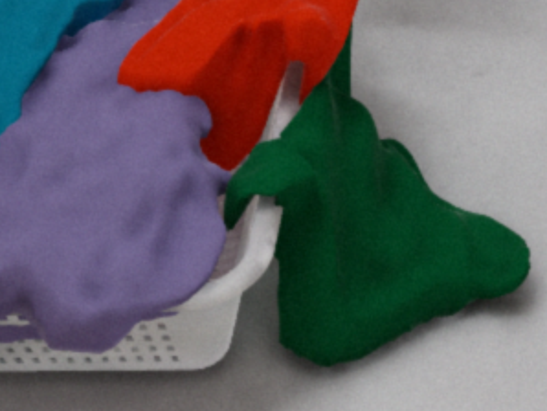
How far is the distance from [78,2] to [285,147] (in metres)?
0.183

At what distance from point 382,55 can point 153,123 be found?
28.4cm

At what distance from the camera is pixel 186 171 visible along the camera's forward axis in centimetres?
80.5

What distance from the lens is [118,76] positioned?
0.867 metres

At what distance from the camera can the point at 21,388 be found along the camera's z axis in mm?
874

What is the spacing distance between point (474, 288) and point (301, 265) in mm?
104

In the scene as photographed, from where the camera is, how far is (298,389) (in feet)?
2.760

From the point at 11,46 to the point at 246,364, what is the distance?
0.232 meters

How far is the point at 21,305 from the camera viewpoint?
2.524 feet

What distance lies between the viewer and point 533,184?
939 mm

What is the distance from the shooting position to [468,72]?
1.036 metres

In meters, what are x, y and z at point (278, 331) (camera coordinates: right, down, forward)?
(0.003, 0.073, 0.877)

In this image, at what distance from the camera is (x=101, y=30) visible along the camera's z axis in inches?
35.40

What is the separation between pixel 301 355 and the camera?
2.778 ft

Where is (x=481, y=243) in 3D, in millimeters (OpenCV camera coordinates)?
(123, 22, 876)

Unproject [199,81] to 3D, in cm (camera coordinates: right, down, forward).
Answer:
(-4.3, -7.1, 85.7)

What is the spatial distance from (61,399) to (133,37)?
215 millimetres
